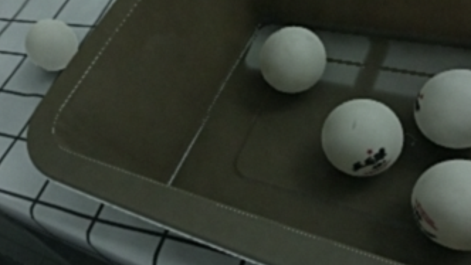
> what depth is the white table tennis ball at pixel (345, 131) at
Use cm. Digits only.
22.5
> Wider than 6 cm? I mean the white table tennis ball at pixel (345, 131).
no
